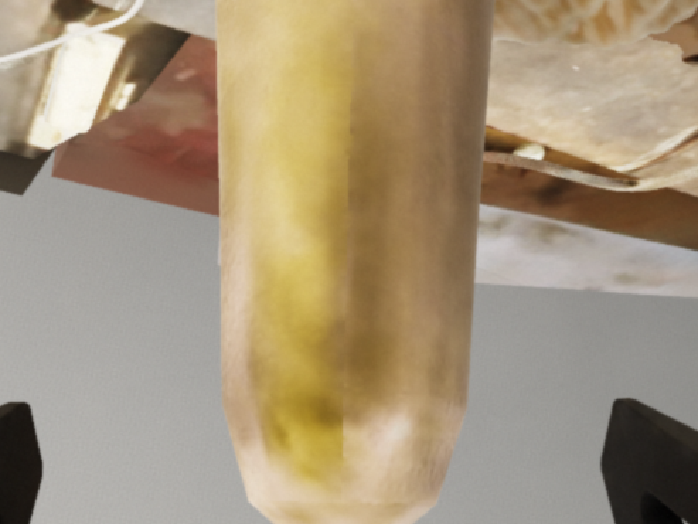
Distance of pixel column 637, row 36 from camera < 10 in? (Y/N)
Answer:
N
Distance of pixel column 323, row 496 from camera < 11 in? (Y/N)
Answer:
Y
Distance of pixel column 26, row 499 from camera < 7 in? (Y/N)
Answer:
Y
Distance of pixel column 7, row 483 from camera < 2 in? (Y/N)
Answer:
N
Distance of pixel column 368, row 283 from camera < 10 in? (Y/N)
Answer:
Y
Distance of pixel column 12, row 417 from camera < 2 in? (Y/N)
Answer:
N
